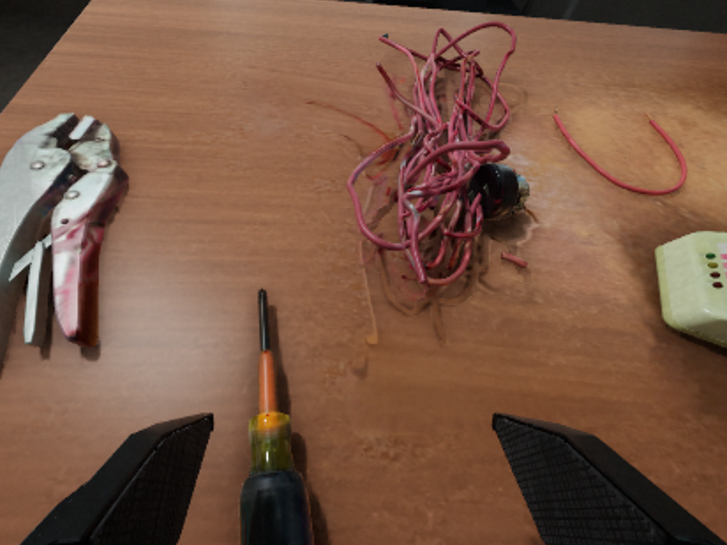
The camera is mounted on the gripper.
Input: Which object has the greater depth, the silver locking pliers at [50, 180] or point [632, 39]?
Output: point [632, 39]
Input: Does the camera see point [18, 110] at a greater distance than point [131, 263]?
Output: Yes.
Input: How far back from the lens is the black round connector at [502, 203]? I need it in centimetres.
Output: 22.9
